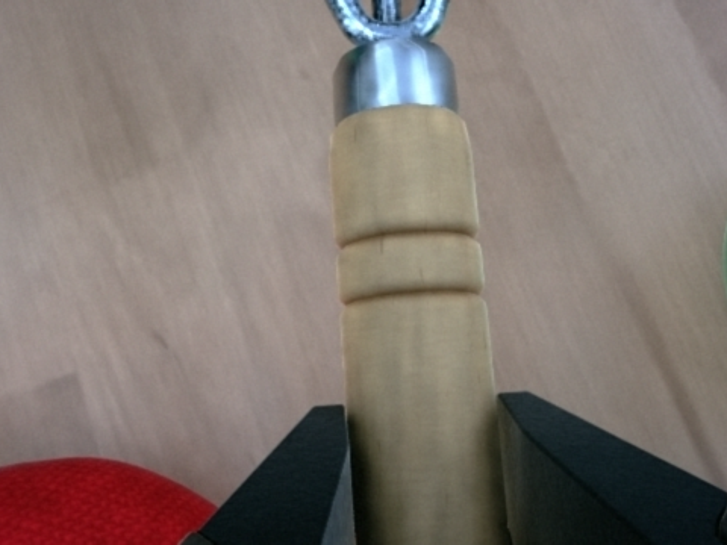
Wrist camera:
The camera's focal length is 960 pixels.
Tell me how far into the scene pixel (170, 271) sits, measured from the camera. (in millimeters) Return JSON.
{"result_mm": 250}
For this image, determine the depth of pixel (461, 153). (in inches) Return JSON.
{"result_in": 4.2}
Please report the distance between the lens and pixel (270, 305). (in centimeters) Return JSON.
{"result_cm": 24.8}
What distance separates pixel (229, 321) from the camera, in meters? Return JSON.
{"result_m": 0.247}
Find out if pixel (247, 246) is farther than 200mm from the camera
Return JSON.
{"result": true}
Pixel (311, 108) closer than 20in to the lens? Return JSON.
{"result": true}
